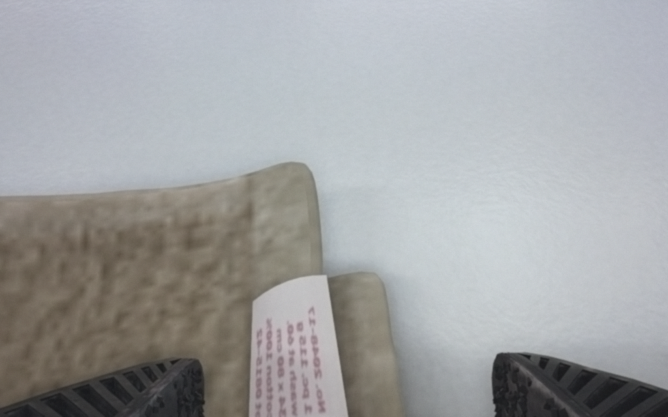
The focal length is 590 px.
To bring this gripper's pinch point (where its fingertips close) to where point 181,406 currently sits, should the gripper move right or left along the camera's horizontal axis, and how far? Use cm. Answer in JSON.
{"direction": "left", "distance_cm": 2.4}

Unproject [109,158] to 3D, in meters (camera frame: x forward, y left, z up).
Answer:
(0.165, 0.063, 0.014)

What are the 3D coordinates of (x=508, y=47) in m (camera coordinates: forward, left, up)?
(0.199, -0.059, 0.054)

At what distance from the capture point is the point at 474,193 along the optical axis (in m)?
0.16

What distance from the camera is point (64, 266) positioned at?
12.4 cm

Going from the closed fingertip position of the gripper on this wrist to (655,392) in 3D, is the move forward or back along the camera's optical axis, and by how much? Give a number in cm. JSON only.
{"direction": "back", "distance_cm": 2.6}

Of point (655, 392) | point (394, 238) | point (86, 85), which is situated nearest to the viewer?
point (655, 392)

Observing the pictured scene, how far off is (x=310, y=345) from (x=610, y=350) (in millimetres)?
67

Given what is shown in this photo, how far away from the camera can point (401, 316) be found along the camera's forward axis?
132 mm

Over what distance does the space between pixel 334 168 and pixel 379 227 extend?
0.02 metres

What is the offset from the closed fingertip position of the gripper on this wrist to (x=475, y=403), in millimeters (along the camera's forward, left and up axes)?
(18, -26, -12)

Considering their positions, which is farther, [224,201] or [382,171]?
[382,171]

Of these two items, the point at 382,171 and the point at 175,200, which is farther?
the point at 382,171

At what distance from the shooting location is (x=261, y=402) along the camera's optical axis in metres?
0.11

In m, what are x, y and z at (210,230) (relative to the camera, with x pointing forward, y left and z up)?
(0.127, 0.027, -0.005)

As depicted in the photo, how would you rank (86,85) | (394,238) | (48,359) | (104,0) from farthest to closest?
(104,0)
(86,85)
(394,238)
(48,359)

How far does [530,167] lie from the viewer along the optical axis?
163 millimetres

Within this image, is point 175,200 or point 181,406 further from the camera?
point 175,200

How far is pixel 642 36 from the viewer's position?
0.666ft

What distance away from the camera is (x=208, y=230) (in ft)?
0.42

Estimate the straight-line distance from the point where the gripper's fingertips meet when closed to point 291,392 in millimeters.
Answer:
11

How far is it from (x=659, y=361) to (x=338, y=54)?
12.9cm

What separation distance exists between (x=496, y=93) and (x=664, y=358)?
9.1 centimetres

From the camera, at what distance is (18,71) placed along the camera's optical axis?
0.19 metres

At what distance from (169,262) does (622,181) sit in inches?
4.70

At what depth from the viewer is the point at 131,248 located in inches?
4.95

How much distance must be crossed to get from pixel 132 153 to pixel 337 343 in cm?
8.6
